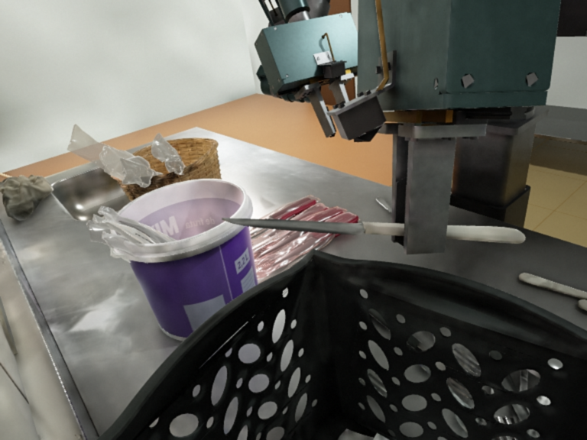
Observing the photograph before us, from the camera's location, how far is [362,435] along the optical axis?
1.271ft

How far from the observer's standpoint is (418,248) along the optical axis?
0.243 m

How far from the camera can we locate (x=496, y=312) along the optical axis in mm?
283

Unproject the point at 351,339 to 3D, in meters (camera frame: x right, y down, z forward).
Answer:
(0.053, 0.110, 0.370)

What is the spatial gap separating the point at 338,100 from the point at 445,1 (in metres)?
0.477

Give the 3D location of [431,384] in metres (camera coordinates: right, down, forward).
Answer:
(0.112, 0.133, 0.327)

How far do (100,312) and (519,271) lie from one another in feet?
2.082

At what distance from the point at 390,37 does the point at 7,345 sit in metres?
0.463

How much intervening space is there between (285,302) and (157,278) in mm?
215

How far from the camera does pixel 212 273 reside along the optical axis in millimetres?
498

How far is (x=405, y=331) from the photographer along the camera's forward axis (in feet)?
1.058

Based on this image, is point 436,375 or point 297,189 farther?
point 297,189

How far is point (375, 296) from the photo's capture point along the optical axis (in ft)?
1.078

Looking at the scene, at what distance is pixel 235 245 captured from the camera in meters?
0.511

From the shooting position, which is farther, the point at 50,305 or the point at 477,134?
the point at 50,305

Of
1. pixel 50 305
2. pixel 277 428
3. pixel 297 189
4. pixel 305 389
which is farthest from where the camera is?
pixel 297 189

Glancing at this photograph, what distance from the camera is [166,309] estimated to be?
1.717 ft
